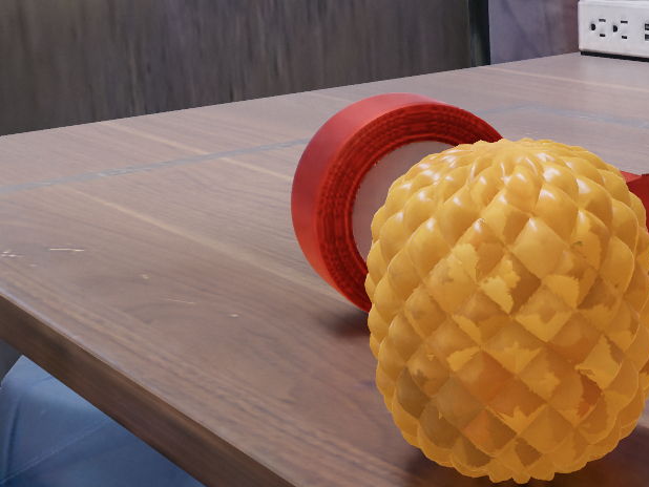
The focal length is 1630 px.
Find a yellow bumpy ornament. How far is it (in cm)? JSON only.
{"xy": [536, 308], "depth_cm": 44.3}
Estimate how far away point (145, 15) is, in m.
2.480
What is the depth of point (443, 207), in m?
0.451
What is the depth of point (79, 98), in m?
2.448
